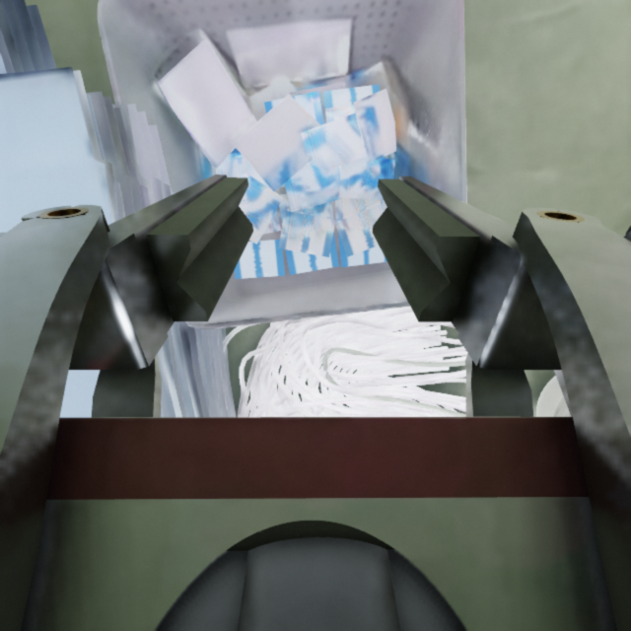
As for the point at (204, 373) and the point at (8, 208), the farther away is the point at (204, 373).
As for the small wrapped packet seen at (364, 174) and the point at (458, 400), the farther away is the point at (458, 400).
The distance from the small white card seen at (197, 73) to the small wrapped packet seen at (364, 174) is 9.3 cm.
